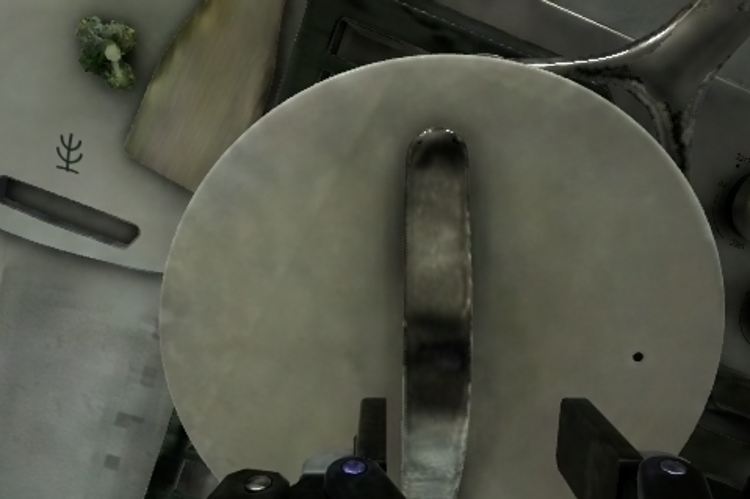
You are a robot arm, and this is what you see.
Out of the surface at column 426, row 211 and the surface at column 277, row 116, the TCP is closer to the surface at column 426, row 211.
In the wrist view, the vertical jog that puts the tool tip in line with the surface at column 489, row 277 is 3.3 cm up.
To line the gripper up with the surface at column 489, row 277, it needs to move 1.2 cm to the right.
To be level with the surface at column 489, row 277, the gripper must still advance 4.4 cm.
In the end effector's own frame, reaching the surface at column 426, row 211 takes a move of 1.1 cm to the left, 5.6 cm up and 3.5 cm forward.
